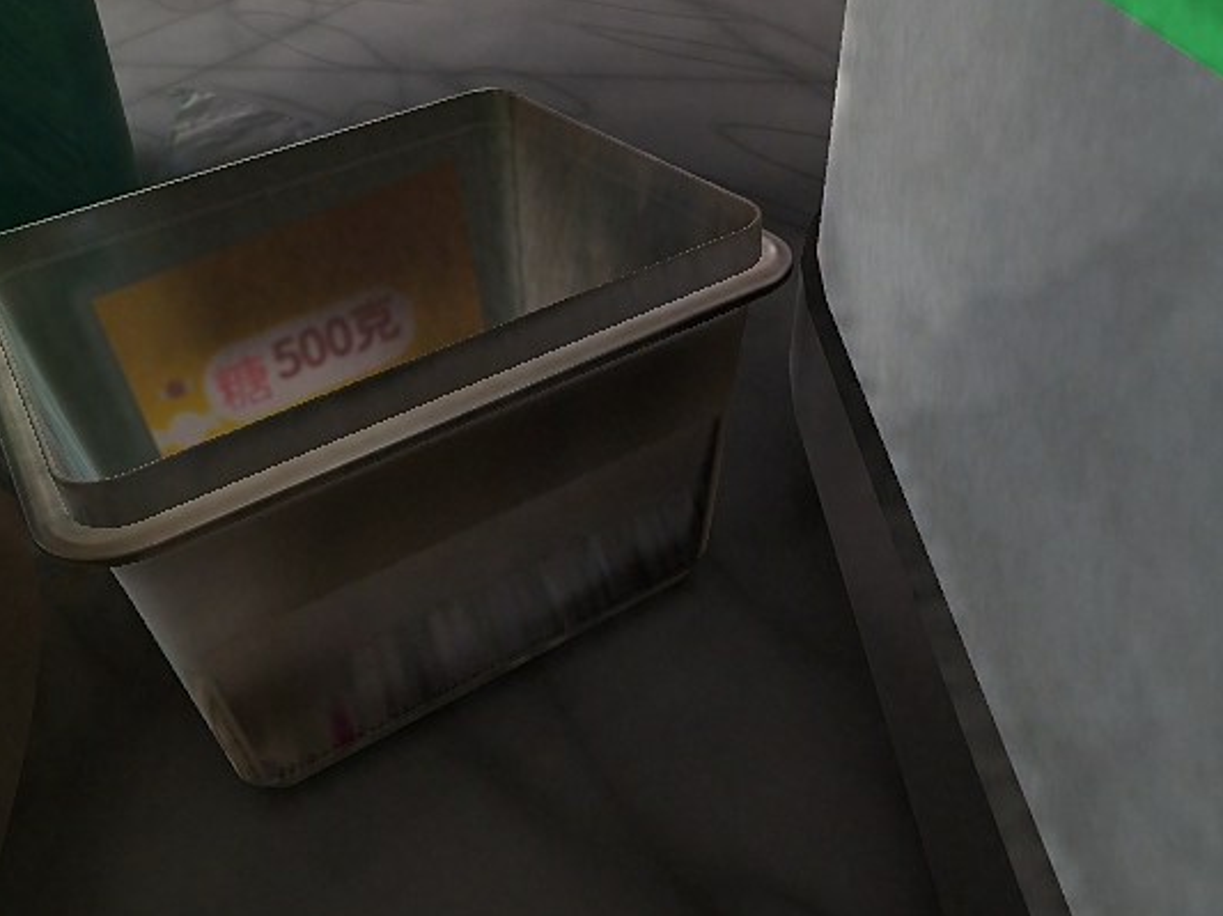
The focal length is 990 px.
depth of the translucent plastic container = 38.1 centimetres
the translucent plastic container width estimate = 18.3 centimetres
